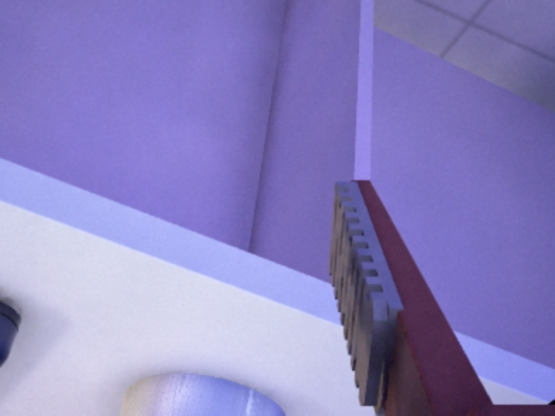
Determine the axial distance between the fingertips and the point at x=538, y=379.
(A) 4 cm
(B) 8 cm
(C) 6 cm
(D) 12 cm
(D)
How close are the fingertips to the point at x=50, y=276, distance-wise?
(A) 30 cm
(B) 16 cm
(B)
what's the side-to-side gap from the fingers to the point at x=538, y=379
(A) left 15 cm
(B) right 15 cm
(B)
